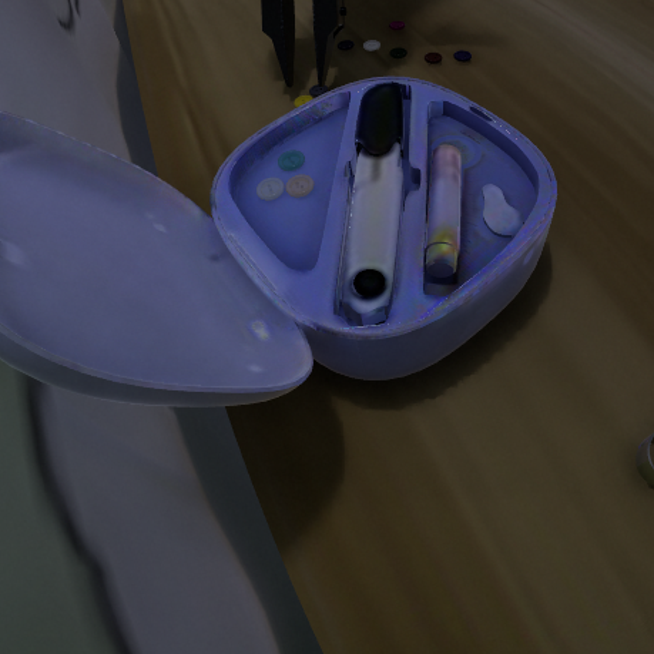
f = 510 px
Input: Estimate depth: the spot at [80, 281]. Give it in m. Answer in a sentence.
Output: It's roughly 0.121 m from the lens.
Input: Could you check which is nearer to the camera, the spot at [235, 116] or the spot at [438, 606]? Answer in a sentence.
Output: The closer one is the spot at [438, 606].
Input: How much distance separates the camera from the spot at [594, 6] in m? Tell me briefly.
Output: Maybe 0.292 m.
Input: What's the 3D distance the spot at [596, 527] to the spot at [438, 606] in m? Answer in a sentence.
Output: The distance is about 0.058 m.
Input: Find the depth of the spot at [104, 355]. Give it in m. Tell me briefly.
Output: Estimated at 0.105 m.
